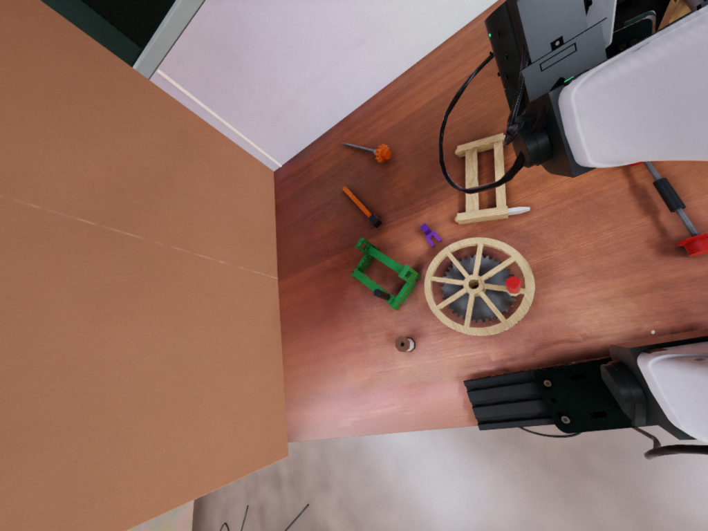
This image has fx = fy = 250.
- What is the true 3D distance from the spot at x=138, y=510 to the wheelset at x=670, y=197 in meters?
- 0.776 meters
- What depth does the camera see the wheelset at x=670, y=197 at in meters?
- 0.308 meters
- the depth at the spot at x=672, y=169 in meters?
- 0.331 meters
- I wonder if the wheel at x=486, y=271 is further away from the camera than the spot at x=146, y=155. (Y/N)
- N
- Is the spot at x=621, y=103 further away from the camera than the spot at x=138, y=510? (Y/N)
- N
- Work out how far the spot at x=106, y=312 is from the camera's viewpoint. [meters]
- 0.366 meters
- Please verify whether the lens is less than 0.42 meters from the spot at x=508, y=131. (Y/N)
- Y
- Can you estimate how far the spot at x=685, y=166 is from the wheel at x=486, y=271 in meters?
- 0.270 meters
